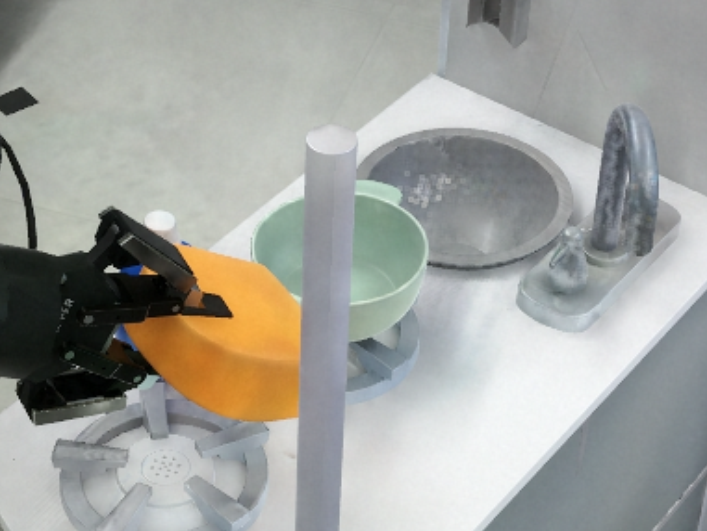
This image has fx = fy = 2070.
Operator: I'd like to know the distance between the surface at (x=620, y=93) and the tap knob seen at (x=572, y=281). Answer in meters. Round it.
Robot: 0.2 m
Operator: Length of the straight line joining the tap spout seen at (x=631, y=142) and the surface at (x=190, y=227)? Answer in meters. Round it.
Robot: 1.6 m
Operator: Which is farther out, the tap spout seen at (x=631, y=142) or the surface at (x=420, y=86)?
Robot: the surface at (x=420, y=86)
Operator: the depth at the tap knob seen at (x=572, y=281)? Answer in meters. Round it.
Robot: 1.4 m
